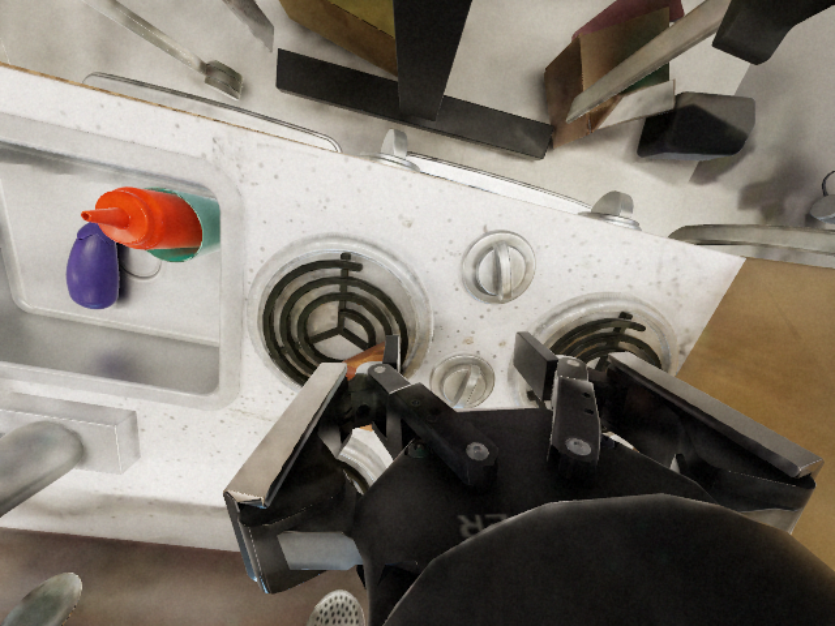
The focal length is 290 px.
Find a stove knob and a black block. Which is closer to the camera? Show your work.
Stove knob: pixel (499, 274), depth ≈ 19.2 cm
Black block: pixel (686, 140), depth ≈ 60.9 cm
Comparison: 19.2 < 60.9
Answer: stove knob
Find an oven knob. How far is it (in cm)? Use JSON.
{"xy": [398, 149], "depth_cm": 20.9}
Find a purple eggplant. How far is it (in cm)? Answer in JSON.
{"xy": [93, 282], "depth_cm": 24.1}
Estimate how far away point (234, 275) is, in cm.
20.1
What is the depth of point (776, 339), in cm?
18.7
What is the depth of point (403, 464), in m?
0.075
